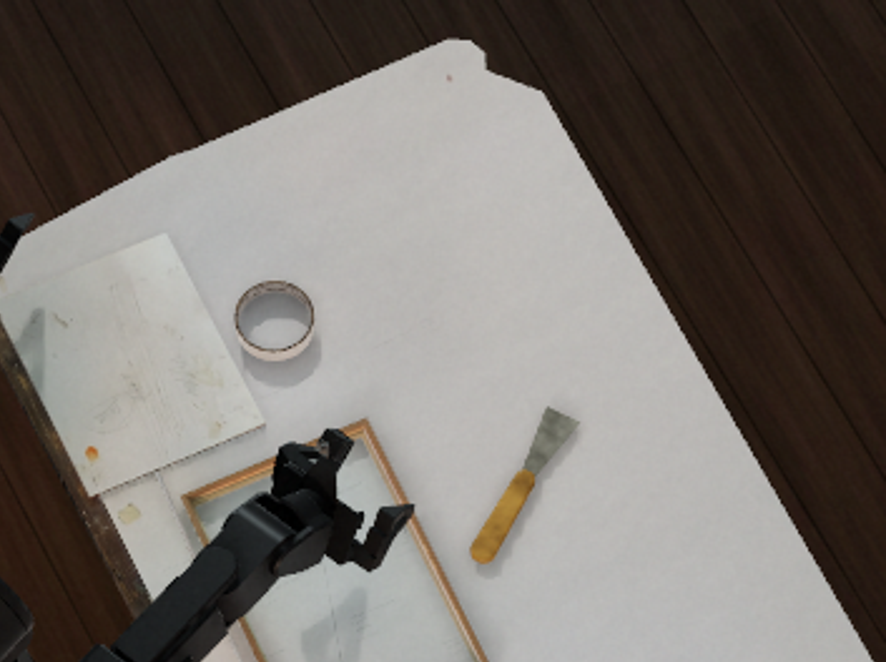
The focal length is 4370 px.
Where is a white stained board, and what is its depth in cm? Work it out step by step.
Pixel: (136, 389)
Edge pixels: (43, 406), (213, 321)
Span in the image = √((213 - 43)² + (406 - 321)²) = 190 px
Real span ≈ 20.3 cm
Distance from the camera = focal length × real span / span in the image = 4370 × 20.3 / 190 = 466.9 cm
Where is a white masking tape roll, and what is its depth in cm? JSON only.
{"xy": [282, 284], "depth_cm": 463.2}
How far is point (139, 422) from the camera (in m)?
4.591
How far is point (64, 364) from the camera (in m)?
4.622
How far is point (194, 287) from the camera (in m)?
4.653
